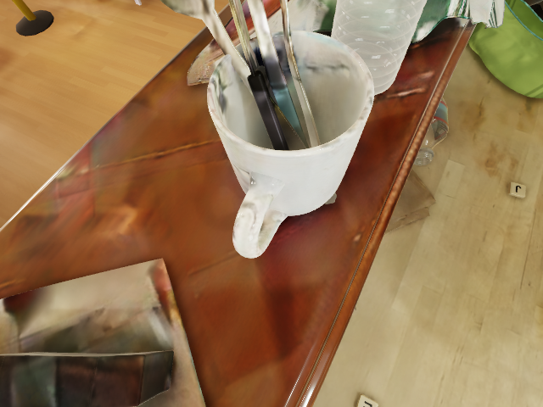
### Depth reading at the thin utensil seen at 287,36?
152 mm

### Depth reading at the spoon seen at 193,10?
145 mm

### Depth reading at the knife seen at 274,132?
172 mm

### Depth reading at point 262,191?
142 mm

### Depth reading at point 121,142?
262 mm

